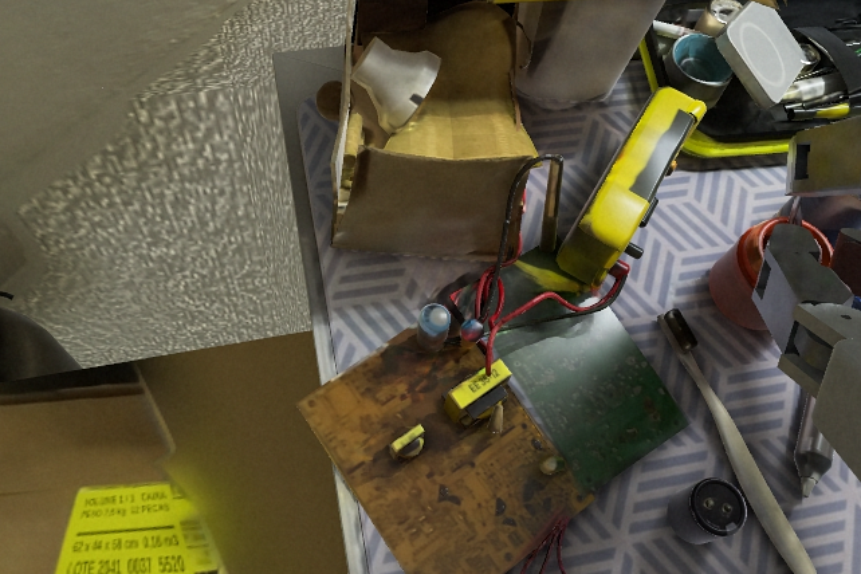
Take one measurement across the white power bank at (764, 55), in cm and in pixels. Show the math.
Physical size ≈ 7.5 cm
Endpoints: (735, 13), (787, 89)
Size in pixels = √((787 − 735)² + (89 − 13)²) = 92 px
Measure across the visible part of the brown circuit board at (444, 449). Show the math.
Physical size ≈ 16.2 cm
Endpoints: (378, 347), (517, 562)
Size in pixels = √((517 − 378)² + (562 − 347)²) = 256 px
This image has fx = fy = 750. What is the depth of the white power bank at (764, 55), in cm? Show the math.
Distance = focal length × physical size / size in pixels = 750 × 7.5 / 92 = 61.1 cm
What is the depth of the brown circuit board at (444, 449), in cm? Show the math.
Distance = focal length × physical size / size in pixels = 750 × 16.2 / 256 = 47.5 cm
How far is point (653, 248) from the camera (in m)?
0.58
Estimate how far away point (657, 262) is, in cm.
57.1
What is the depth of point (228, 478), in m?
0.59
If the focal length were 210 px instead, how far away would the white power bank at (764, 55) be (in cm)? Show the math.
Distance = focal length × physical size / size in pixels = 210 × 7.5 / 92 = 17.1 cm
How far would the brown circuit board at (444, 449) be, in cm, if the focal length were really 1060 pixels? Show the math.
Distance = focal length × physical size / size in pixels = 1060 × 16.2 / 256 = 67.1 cm
